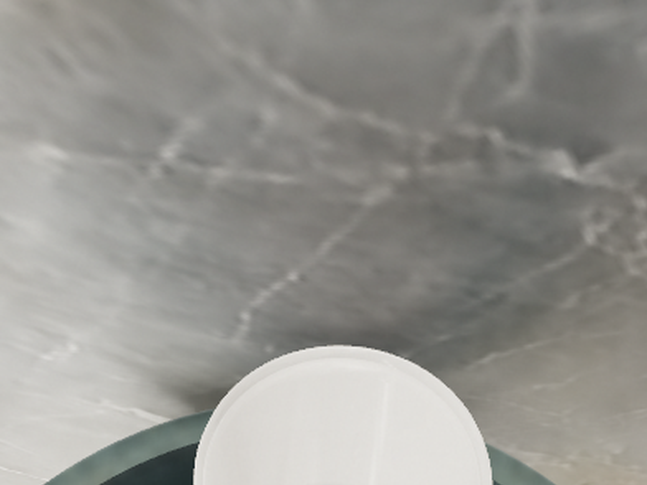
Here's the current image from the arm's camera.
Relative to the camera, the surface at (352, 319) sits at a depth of 78 millimetres.
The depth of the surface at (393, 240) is 65 millimetres.
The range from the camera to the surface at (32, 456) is 126 millimetres.
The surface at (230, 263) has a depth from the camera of 69 millimetres.
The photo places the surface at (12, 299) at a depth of 77 millimetres.
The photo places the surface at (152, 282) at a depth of 73 millimetres.
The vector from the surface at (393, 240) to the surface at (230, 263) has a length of 14 millimetres.
